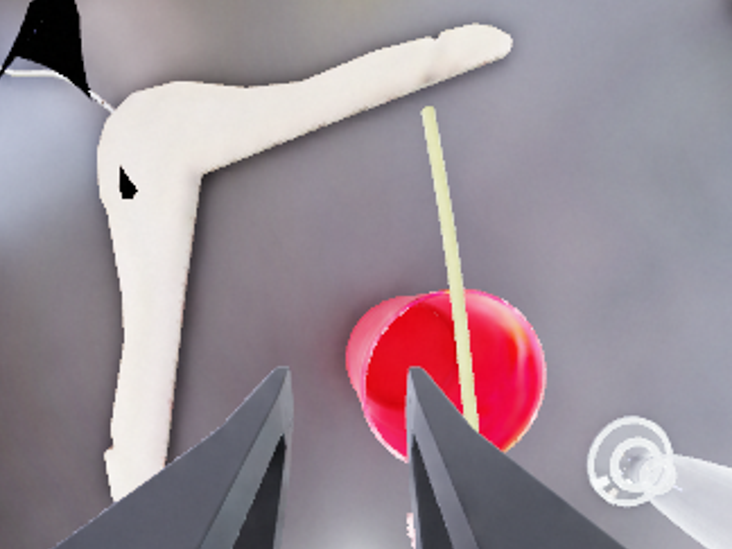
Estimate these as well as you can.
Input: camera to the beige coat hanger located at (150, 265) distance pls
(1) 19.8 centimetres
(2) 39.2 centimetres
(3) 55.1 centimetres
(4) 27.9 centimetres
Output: 4
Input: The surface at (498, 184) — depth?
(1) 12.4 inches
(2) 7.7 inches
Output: 1
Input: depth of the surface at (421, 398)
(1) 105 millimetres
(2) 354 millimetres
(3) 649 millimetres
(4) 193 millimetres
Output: 1
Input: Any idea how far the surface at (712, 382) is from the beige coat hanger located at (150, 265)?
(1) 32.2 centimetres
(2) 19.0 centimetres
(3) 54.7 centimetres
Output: 1
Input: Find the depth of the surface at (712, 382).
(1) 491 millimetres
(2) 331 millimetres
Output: 2
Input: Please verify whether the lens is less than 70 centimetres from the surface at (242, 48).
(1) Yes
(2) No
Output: 1
